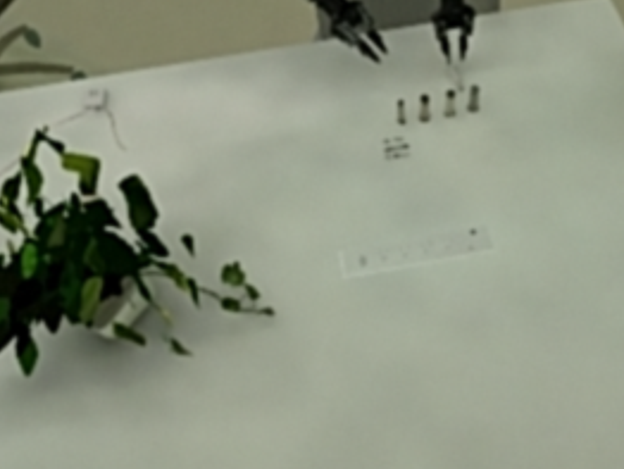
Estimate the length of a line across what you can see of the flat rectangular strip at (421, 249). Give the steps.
True size ≈ 29.4 cm
Endpoints: (341, 264), (492, 237)
Size in the image = √((492 − 341)² + (264 − 237)²) = 153 px
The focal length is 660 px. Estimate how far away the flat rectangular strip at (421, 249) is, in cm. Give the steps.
Depth = focal length × true size ÷ size in the image = 660 × 29.4 ÷ 153 = 126.8 cm
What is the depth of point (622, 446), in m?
1.051
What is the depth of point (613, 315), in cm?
117.3
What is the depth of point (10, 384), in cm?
115.9
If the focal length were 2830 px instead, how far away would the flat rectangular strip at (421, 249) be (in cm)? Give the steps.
Depth = focal length × true size ÷ size in the image = 2830 × 29.4 ÷ 153 = 543.8 cm
